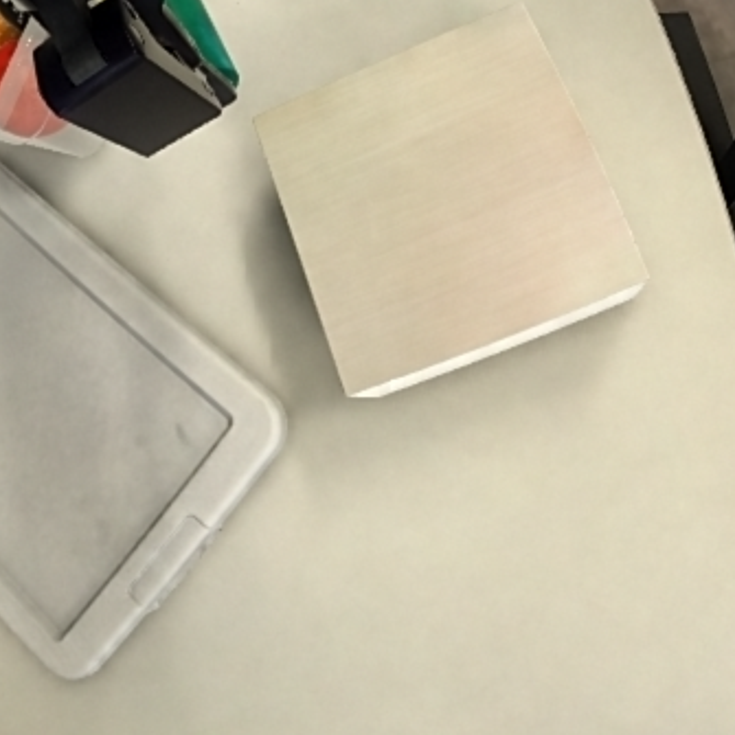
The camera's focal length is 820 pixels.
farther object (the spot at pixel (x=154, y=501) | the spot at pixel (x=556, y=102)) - The spot at pixel (x=154, y=501)
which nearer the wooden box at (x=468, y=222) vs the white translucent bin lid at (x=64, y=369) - The wooden box
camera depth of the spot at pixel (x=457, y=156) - 33cm
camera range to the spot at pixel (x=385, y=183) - 34cm
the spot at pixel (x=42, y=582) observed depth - 42cm
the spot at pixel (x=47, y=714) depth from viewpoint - 43cm
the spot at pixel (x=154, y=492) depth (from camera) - 41cm
